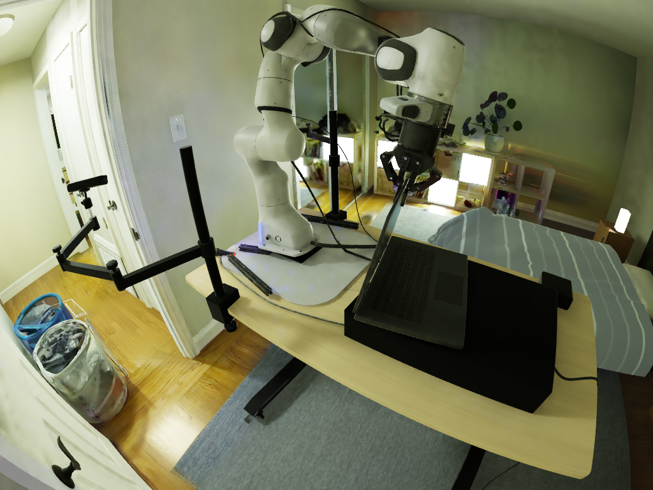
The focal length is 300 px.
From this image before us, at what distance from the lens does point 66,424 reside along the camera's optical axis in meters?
0.620

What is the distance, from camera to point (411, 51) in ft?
1.398

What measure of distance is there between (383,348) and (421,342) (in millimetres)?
102

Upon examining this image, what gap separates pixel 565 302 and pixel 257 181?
101.3 centimetres

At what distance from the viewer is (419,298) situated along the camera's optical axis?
621 millimetres

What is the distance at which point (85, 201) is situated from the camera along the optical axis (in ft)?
2.335

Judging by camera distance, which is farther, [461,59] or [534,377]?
[534,377]

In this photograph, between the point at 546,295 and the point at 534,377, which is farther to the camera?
the point at 546,295

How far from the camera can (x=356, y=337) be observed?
0.661m

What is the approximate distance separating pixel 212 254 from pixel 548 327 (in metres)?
0.826

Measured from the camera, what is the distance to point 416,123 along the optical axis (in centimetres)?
48.2

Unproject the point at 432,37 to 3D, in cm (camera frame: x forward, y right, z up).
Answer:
(39.2, 17.9, 34.8)

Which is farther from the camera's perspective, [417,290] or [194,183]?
[417,290]

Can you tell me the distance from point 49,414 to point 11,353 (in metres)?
0.254

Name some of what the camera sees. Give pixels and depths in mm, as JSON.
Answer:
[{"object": "light switch plate", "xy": [175, 121], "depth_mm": 1209}, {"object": "laptop", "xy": [422, 291], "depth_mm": 642}]

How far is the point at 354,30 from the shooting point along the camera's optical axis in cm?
56.1

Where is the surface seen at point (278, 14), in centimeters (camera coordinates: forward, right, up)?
(63.3, -13.0, 63.0)

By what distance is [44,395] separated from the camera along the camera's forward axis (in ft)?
2.031
